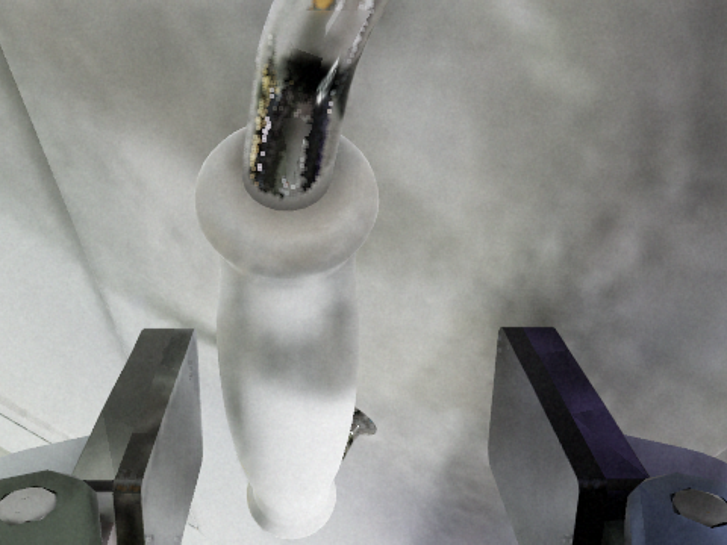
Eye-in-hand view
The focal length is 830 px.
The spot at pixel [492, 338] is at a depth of 12.9 cm.
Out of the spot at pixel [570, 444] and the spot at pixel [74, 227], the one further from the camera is the spot at pixel [74, 227].
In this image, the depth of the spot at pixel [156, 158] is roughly 13.5 cm.
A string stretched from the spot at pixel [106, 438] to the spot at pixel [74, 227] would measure 10.7 cm.
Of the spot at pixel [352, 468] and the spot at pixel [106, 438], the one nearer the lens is the spot at pixel [106, 438].
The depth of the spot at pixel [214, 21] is 10.2 cm.
